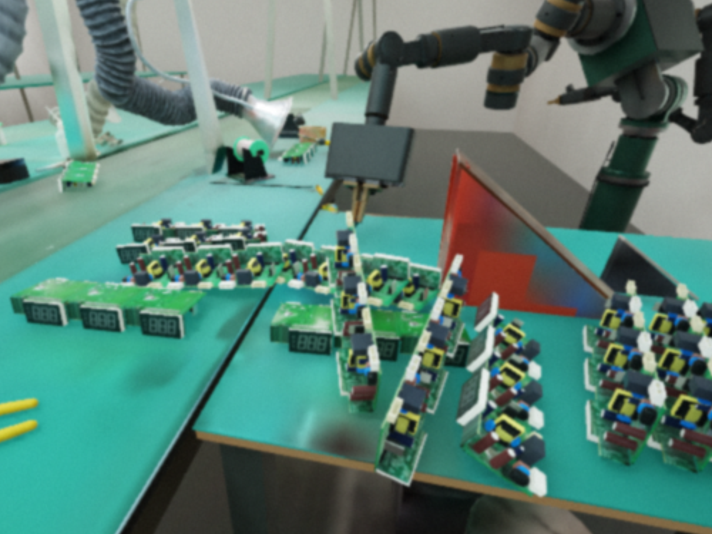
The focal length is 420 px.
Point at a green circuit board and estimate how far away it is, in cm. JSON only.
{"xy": [242, 274], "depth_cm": 49.8}
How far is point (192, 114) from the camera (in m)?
1.086
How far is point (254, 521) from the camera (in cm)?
43.5
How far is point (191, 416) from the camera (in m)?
0.372
